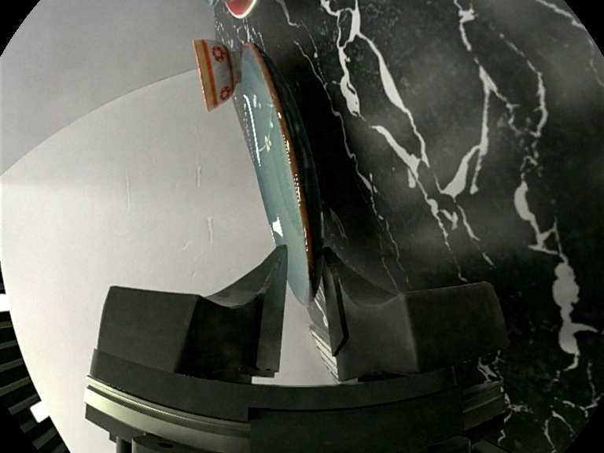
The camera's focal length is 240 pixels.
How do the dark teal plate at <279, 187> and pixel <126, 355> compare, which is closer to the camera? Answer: It looks like pixel <126, 355> is nearer.
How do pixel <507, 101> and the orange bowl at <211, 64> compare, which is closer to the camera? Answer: It looks like pixel <507, 101> is nearer.
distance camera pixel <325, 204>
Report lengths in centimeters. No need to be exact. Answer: Approximately 17 centimeters.
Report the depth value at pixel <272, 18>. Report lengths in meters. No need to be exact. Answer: It's 0.13 meters away.
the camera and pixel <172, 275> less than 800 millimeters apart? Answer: Yes
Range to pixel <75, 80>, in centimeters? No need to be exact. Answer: About 32 centimeters from the camera.
